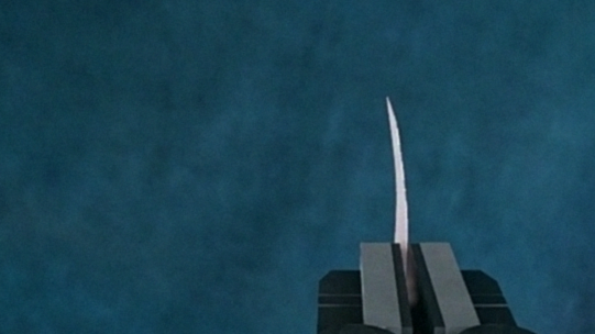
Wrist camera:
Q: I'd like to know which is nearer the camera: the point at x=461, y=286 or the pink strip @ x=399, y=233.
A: point at x=461, y=286
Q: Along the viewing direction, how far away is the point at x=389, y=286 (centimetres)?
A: 17.6
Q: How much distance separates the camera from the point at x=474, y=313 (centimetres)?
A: 16.7
